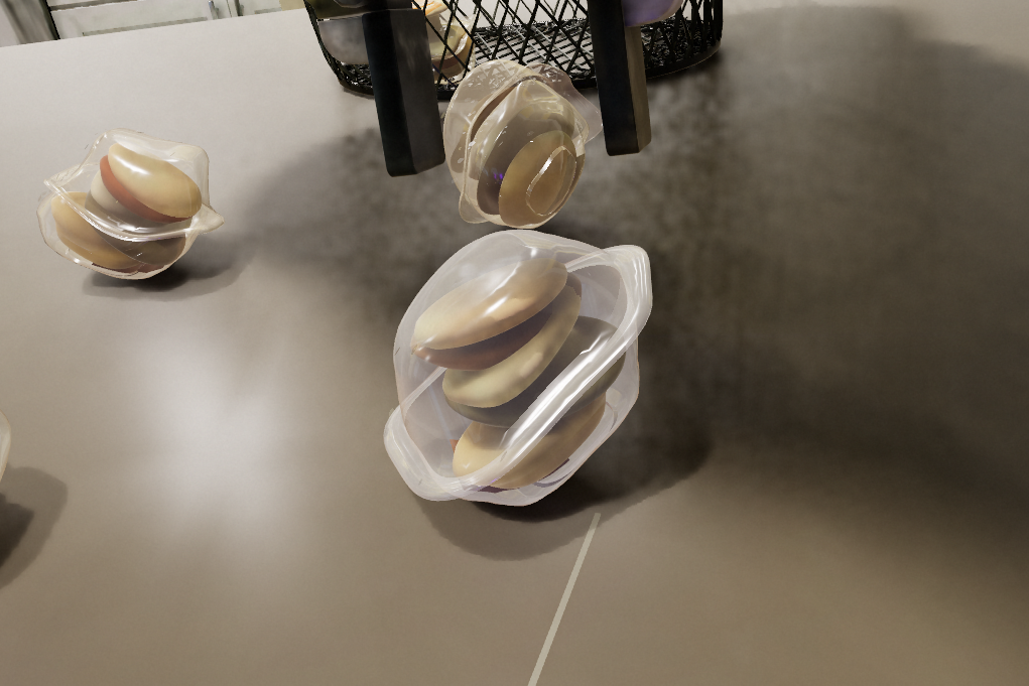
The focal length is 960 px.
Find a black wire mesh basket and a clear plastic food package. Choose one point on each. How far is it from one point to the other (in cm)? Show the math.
Black wire mesh basket: at (445, 93), depth: about 34.4 cm
Clear plastic food package: at (125, 199), depth: about 20.9 cm
Difference in the image plane: about 7.7 cm
Depth difference = 34.4 - 20.9 = 13.5 cm
Straight-line distance = sqrt(difference in the image plane^2 + depth difference^2) = sqrt(7.7^2 + 13.5^2) = 15.5 cm
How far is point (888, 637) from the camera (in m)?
0.110
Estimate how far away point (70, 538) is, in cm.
14.4
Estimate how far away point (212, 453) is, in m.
0.160
